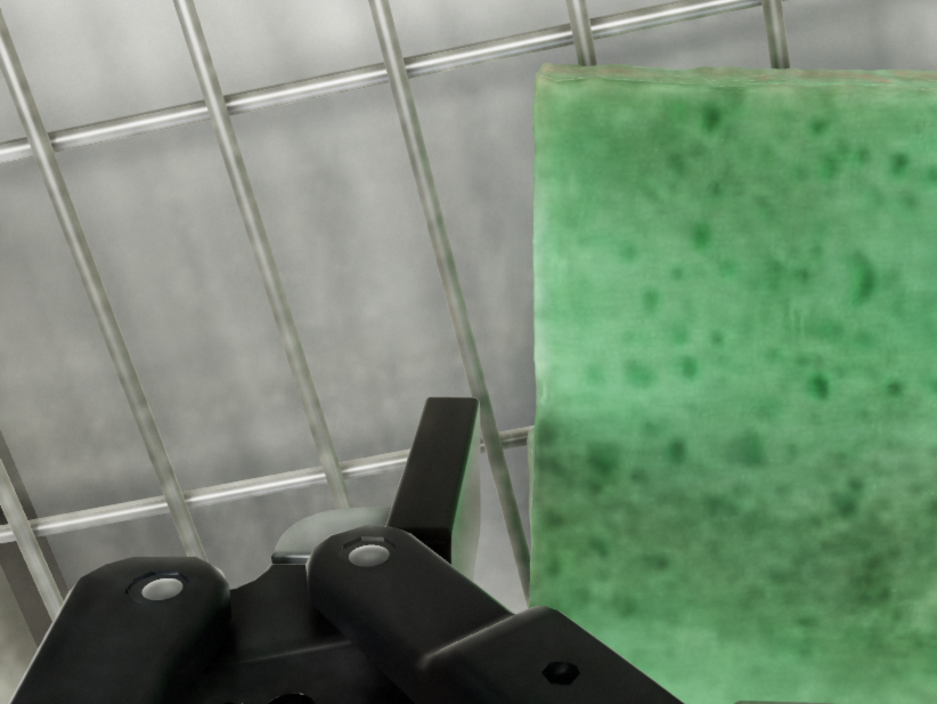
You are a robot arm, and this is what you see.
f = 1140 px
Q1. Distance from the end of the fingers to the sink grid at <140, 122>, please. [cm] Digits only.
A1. 10.2

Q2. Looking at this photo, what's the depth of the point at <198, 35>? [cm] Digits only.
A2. 16.1

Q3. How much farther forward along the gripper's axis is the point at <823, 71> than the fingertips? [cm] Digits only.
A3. 1.1

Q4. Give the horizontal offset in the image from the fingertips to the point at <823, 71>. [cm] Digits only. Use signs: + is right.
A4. +0.7

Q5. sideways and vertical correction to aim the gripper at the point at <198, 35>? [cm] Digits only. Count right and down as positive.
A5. -8.1, -5.5

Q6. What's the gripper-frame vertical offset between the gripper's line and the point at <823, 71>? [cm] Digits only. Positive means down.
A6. -5.0

